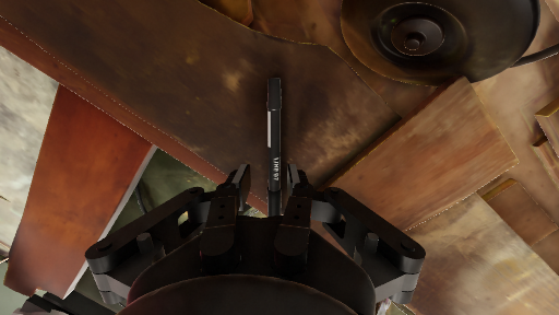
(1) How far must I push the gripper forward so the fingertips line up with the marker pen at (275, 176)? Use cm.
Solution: 0.8 centimeters
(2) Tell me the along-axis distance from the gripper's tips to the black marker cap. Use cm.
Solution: 0.7 centimeters
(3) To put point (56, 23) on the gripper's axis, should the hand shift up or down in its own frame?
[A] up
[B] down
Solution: [A]
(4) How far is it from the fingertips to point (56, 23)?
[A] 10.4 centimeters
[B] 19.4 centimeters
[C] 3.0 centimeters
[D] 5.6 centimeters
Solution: [B]
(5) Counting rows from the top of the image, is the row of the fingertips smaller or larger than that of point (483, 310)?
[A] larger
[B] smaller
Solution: [B]
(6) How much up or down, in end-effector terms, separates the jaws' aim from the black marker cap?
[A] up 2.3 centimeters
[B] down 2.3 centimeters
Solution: [B]
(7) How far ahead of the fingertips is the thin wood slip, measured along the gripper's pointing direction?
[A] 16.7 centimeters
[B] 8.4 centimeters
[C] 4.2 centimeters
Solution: [C]
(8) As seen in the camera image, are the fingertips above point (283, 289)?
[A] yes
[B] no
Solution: [A]
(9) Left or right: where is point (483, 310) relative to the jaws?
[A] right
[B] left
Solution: [A]
